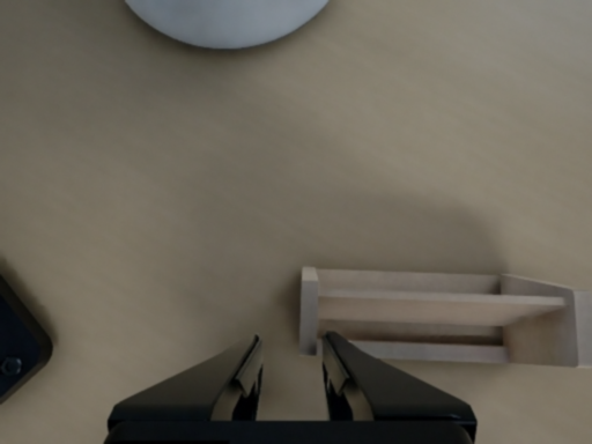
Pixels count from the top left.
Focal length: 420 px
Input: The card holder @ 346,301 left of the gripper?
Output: No.
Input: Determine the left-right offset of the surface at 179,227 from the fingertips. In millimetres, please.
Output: Left by 60 millimetres.
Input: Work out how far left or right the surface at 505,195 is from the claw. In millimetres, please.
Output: Right by 110 millimetres.
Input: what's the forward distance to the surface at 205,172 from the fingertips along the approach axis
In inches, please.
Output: 3.2 inches.
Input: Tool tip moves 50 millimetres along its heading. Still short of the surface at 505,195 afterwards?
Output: Yes.
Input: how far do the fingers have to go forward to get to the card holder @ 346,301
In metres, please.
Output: 0.006 metres.
